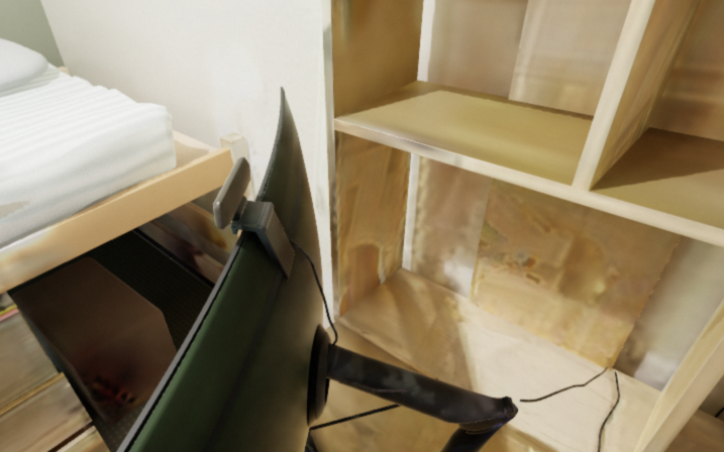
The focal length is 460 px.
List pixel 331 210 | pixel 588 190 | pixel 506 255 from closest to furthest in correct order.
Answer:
pixel 588 190 → pixel 331 210 → pixel 506 255

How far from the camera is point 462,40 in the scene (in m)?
0.917

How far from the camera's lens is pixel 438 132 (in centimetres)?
73.8

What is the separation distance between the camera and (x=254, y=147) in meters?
1.485

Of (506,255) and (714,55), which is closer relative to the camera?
(714,55)

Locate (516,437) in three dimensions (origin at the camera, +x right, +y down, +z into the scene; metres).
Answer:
(0.270, 0.379, 0.841)

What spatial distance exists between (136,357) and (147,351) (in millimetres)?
46

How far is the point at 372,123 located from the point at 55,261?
91.7 cm

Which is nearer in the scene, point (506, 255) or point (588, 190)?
point (588, 190)

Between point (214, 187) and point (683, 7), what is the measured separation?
3.945 ft

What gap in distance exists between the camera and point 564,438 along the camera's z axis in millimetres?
827

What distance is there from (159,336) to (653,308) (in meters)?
1.505

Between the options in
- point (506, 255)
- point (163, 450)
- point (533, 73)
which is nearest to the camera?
point (163, 450)

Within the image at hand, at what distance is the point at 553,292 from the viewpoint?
0.955 m

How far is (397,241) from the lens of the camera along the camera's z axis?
114.1cm

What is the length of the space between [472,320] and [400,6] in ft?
2.137

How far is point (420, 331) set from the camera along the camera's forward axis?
102.7cm

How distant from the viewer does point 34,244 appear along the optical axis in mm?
1056

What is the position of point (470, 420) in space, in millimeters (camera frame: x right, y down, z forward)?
(128, 237, 566)

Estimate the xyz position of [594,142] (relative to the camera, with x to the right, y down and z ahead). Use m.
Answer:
(0.252, -0.089, 0.562)

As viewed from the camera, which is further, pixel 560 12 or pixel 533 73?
pixel 533 73

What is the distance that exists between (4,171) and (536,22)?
1.116m

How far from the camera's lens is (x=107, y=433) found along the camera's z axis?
5.196 feet
